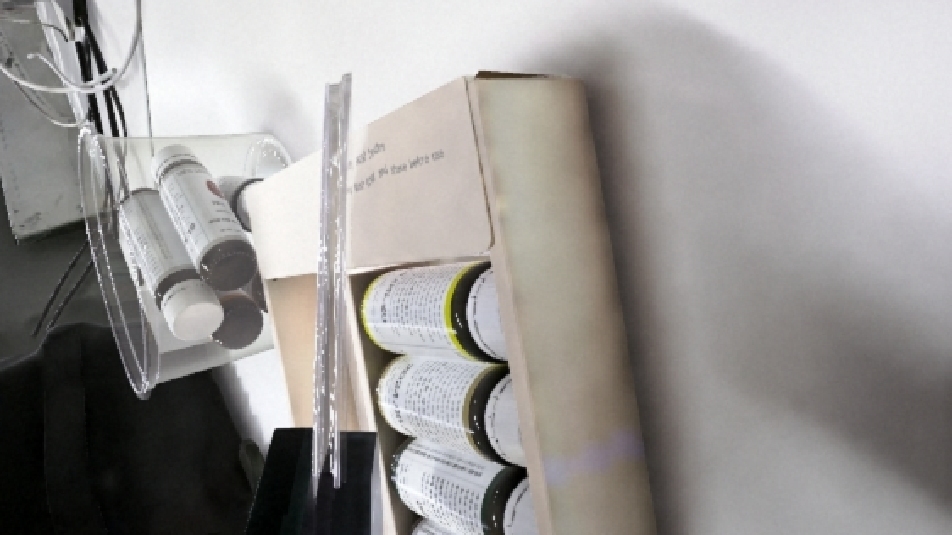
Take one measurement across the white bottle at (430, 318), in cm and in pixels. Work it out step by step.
Physical size ≈ 2.3 cm
Opposite edges: (425, 267), (435, 356)
Apparent size = √((435 - 425)² + (356 - 267)²) = 90 px
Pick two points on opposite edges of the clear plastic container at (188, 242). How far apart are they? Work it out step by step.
Physical size ≈ 9.9 cm
Opposite edges: (176, 377), (186, 135)
Apparent size = √((186 - 176)² + (377 - 135)²) = 242 px
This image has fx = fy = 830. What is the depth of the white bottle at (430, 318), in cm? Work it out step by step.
Distance from the camera = focal length × physical size / apparent size = 830 × 2.3 / 90 = 21.2 cm
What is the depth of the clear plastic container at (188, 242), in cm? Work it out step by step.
Distance from the camera = focal length × physical size / apparent size = 830 × 9.9 / 242 = 34.0 cm
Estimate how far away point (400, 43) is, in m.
0.24
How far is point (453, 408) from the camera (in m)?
0.19
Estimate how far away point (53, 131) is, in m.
1.19
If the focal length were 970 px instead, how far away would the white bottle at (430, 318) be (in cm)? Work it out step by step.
Distance from the camera = focal length × physical size / apparent size = 970 × 2.3 / 90 = 24.8 cm
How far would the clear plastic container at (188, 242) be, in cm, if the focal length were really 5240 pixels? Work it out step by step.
Distance from the camera = focal length × physical size / apparent size = 5240 × 9.9 / 242 = 214.4 cm
